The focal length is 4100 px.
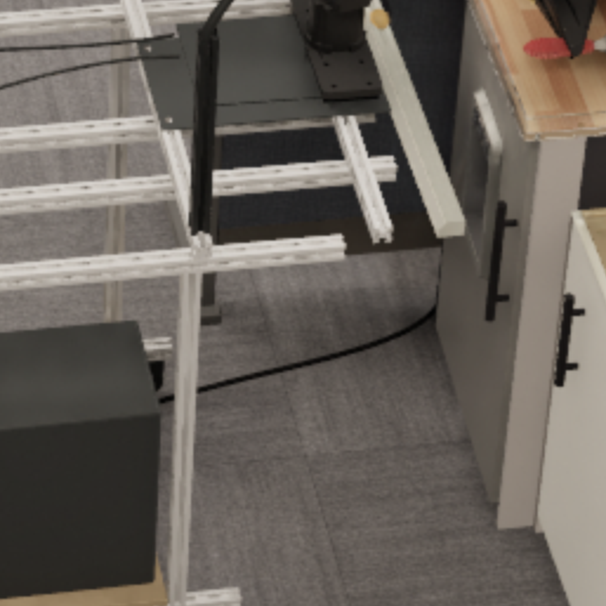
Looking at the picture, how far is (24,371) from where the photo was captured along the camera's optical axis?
451.7 centimetres

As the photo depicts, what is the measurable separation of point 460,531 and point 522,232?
44.9cm

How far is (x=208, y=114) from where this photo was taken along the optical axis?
4216 mm

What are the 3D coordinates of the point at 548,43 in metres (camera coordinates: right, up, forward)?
(0.272, 0.287, 4.530)

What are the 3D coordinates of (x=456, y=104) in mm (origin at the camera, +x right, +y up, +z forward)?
(183, 236, 4884)

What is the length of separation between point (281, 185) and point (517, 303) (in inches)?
14.65

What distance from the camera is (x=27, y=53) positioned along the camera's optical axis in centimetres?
554.4

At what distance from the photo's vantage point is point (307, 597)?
187.76 inches

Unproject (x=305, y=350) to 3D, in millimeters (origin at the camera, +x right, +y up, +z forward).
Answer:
(3, -59, 5105)

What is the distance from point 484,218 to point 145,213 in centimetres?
70.7

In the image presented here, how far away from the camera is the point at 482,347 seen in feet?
15.89

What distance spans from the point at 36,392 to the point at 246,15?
0.52 metres

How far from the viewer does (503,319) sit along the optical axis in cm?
471.6

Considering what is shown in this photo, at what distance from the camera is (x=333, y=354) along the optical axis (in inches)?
200.33

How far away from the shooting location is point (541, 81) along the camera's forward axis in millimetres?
4557

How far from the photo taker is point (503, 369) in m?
4.74

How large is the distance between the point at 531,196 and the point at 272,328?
658 mm
